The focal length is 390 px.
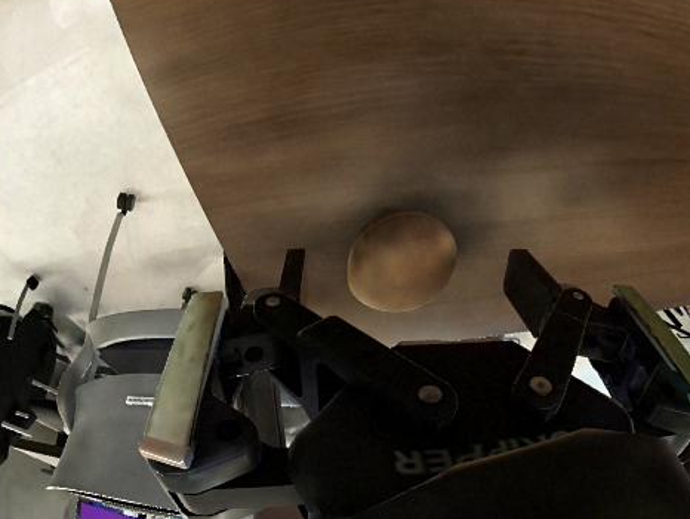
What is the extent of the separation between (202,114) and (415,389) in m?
0.13

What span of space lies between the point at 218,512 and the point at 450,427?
54 millimetres

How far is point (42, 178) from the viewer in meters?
0.94

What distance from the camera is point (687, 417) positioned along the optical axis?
2.53 inches

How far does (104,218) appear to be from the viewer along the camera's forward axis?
1091 mm

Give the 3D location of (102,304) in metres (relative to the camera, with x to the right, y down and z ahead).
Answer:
(-1.053, 0.179, 1.448)

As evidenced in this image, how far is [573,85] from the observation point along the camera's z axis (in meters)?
0.13

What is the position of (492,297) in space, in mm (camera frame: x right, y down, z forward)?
(93, 23, 232)

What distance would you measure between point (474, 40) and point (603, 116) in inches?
2.75

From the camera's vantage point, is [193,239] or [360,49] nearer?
[360,49]

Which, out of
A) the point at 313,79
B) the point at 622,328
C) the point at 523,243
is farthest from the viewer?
the point at 523,243

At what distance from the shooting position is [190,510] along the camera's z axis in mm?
66

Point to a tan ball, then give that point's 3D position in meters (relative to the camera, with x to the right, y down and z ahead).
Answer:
[406,260], at (0.025, 0.000, 0.159)

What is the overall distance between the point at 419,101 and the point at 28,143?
1.23 metres

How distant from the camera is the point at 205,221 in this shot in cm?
112.6

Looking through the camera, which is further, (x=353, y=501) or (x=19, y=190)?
(x=19, y=190)

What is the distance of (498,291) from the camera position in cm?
22.7

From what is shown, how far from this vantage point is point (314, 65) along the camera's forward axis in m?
0.13
